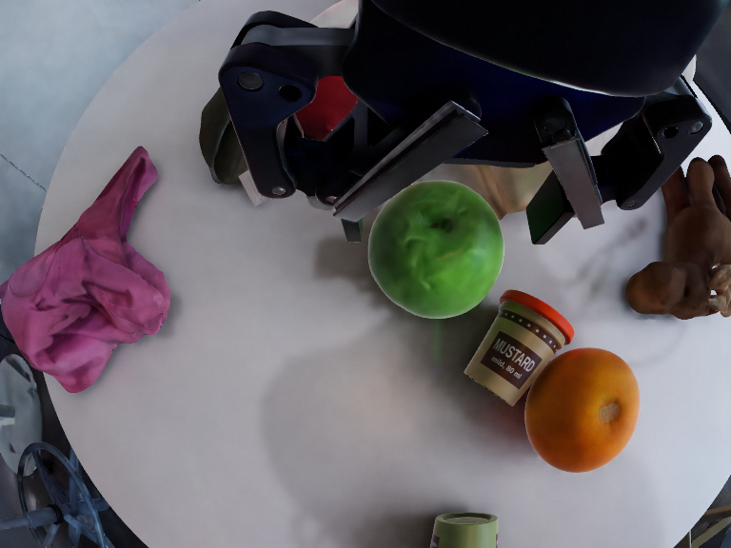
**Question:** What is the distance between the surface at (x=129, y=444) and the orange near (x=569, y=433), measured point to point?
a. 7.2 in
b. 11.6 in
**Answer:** b

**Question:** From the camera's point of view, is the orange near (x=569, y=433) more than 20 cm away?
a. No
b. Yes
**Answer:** a

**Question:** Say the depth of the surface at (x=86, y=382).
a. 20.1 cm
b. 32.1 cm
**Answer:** a

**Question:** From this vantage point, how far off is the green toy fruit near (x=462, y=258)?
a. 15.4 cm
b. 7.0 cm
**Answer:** a

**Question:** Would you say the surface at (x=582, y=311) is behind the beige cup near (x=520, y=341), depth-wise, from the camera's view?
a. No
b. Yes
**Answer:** b

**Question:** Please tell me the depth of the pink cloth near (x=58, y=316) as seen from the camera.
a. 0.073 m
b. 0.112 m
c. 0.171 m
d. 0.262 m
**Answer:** c

